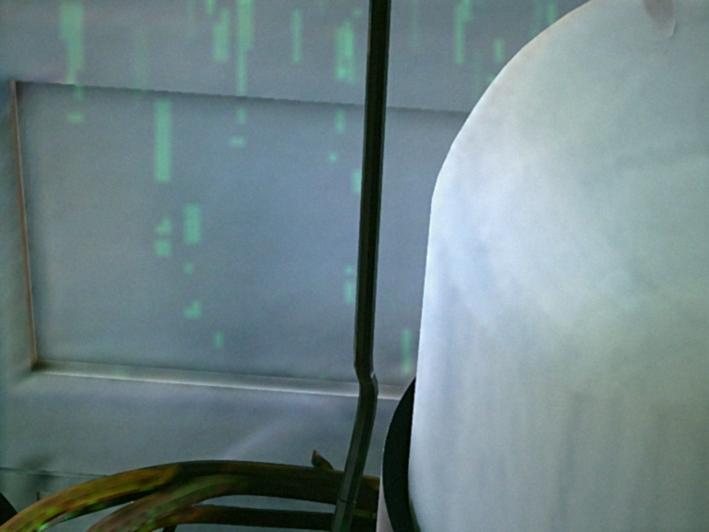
range offset the spot at (166, 112) behind the spot at (478, 461) ... 336 millimeters
the spot at (525, 235) camera depth ... 365 millimeters
depth offset the spot at (150, 338) relative to the spot at (610, 361) ... 433 millimeters
the spot at (436, 342) camera depth ... 393 millimeters
